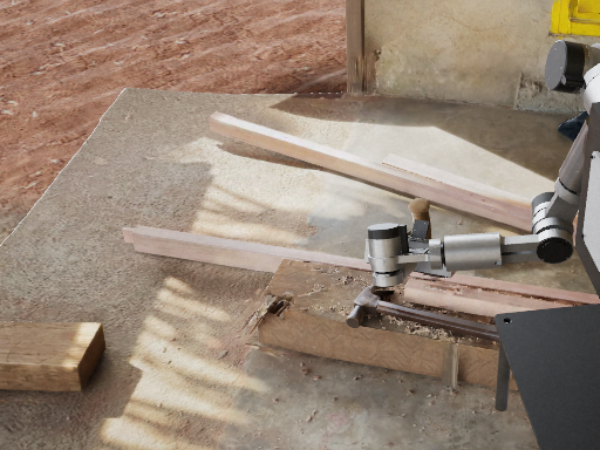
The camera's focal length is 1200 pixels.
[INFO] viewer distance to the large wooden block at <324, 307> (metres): 2.24
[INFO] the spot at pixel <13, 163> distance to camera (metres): 3.09
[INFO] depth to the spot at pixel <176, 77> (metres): 3.42
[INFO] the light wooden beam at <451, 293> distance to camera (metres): 2.21
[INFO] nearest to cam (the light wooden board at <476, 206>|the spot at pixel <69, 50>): light wooden board at <476, 206>
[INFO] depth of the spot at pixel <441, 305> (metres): 2.23
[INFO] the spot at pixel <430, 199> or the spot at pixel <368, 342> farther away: spot at pixel <430, 199>
